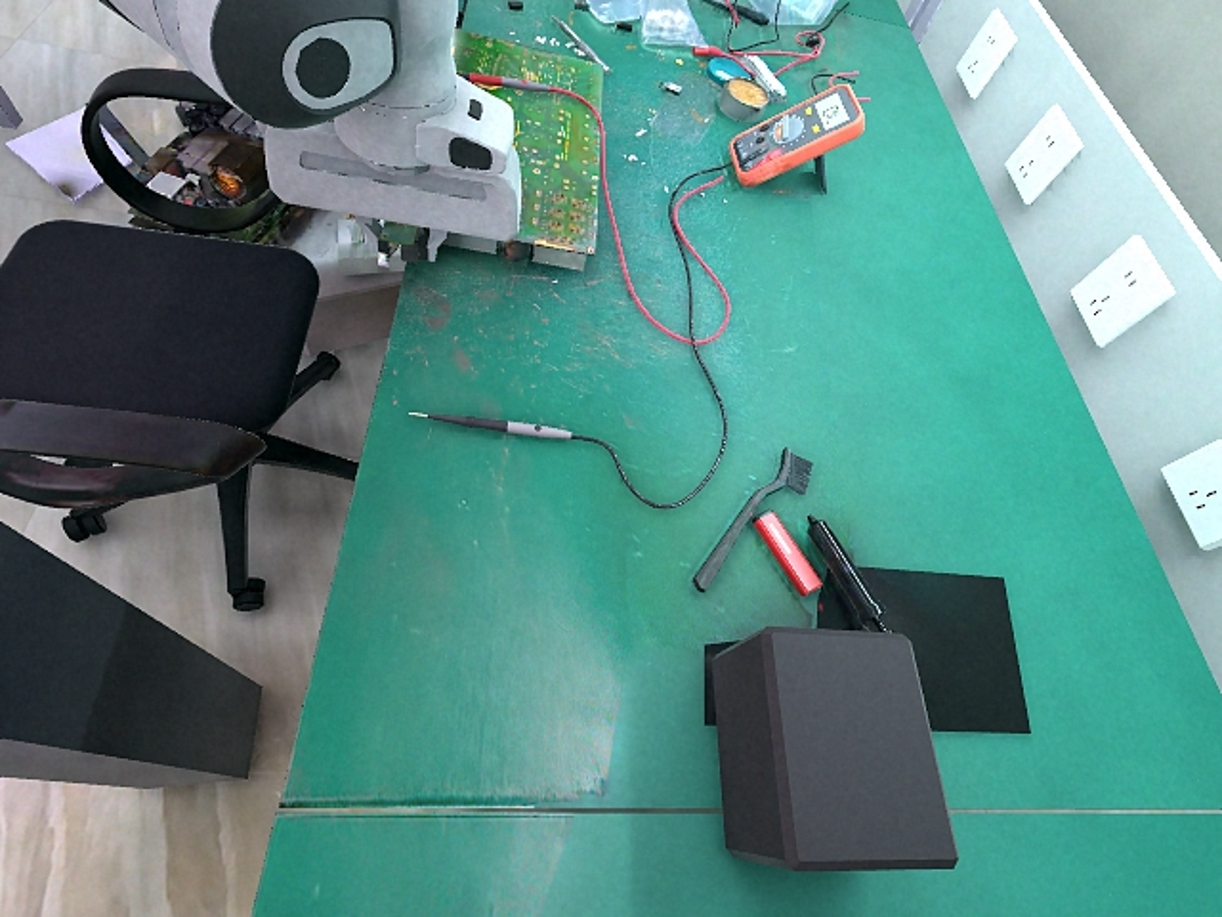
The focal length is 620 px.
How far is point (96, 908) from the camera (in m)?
0.874
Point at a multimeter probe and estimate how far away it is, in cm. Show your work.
Location: (457, 421)
Edge pixels: (414, 415), (570, 434)
Size in the image = √((570 - 414)² + (434 - 415)²) = 157 px
True size ≈ 13.0 cm
Distance = focal length × true size / size in the image = 620 × 13.0 / 157 = 51.3 cm
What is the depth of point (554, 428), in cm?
52.8
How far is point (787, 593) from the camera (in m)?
0.505
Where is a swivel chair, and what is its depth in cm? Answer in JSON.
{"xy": [138, 346], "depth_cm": 80.9}
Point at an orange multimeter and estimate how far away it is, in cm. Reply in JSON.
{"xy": [802, 144], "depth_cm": 72.4}
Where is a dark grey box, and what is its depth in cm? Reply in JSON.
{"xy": [835, 789], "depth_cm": 34.2}
